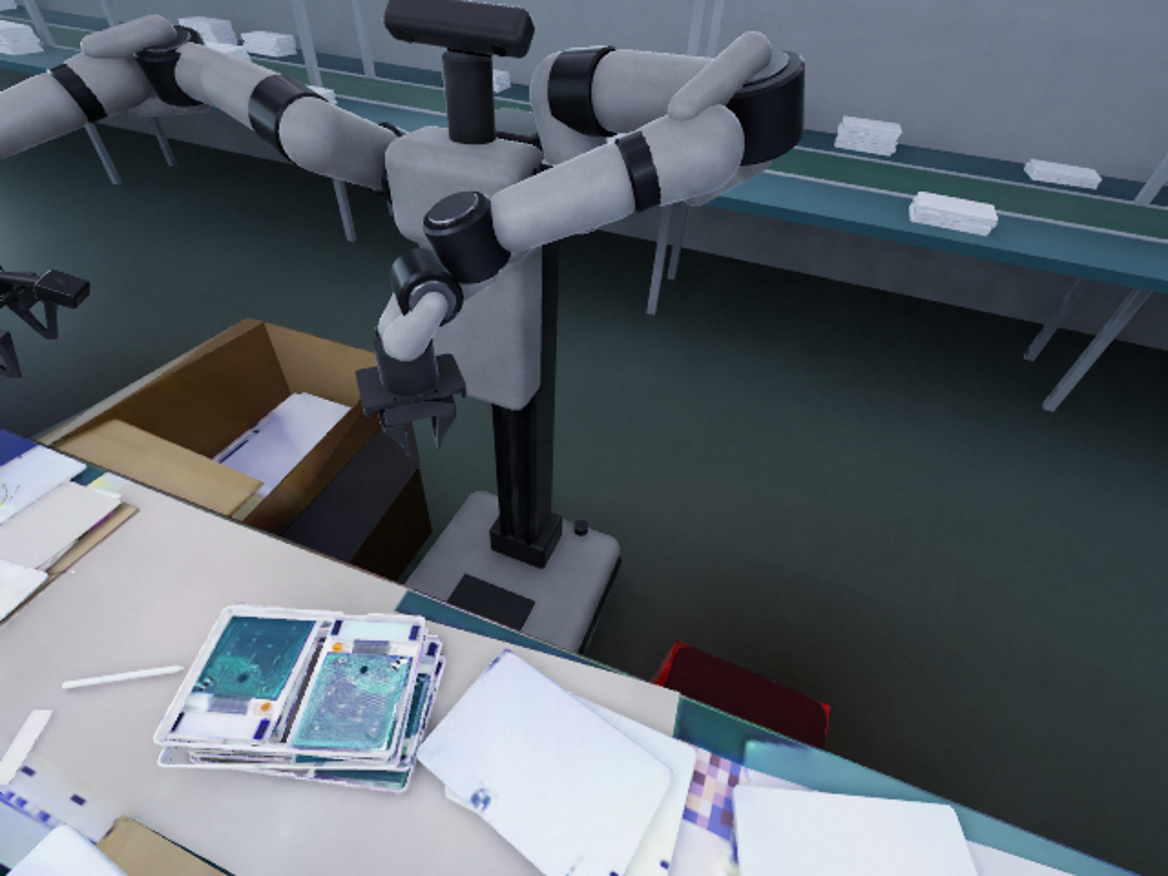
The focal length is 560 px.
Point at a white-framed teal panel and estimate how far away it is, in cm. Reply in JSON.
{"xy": [358, 703], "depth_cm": 61.6}
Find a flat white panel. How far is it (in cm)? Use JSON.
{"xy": [528, 796], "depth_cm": 59.6}
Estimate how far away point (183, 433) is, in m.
1.330
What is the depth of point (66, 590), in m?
0.767
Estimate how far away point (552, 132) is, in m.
0.661
